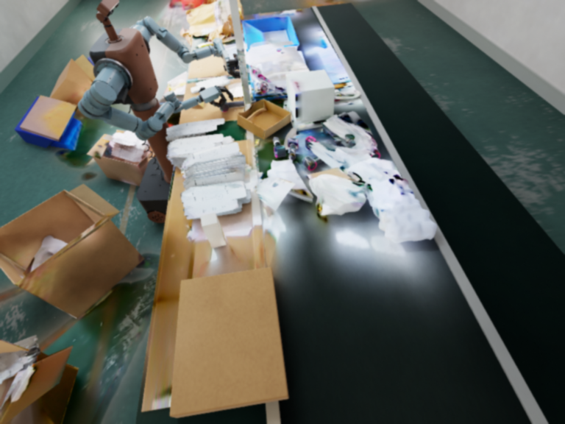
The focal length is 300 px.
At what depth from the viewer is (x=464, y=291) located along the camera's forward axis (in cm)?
106.8

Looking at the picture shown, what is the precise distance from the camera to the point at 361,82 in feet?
6.595

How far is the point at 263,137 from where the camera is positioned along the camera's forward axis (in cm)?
166.4

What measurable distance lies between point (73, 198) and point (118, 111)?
2.494 ft

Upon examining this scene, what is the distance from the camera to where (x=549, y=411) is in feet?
2.765

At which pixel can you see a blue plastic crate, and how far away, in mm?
(67, 140), 2862 mm

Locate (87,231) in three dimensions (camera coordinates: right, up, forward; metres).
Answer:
(-1.071, -0.107, 1.619)

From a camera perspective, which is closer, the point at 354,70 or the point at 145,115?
the point at 145,115

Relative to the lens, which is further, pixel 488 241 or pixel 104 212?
pixel 104 212

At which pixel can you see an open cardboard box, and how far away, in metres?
(84, 277), 1.738 metres

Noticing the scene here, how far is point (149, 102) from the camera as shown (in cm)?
167.0

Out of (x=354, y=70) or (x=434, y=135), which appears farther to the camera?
(x=354, y=70)

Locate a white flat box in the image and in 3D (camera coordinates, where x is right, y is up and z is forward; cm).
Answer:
[190,127], at (-54.3, 49.5, 173.6)

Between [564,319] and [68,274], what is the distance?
2.235m

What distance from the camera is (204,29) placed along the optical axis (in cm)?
269.2

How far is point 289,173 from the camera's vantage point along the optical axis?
141.8 centimetres

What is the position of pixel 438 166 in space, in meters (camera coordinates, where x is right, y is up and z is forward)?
(0.780, 0.226, 1.472)

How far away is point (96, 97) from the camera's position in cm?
122.3

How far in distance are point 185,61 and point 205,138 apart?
792mm

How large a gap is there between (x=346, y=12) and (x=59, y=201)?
2.870 metres
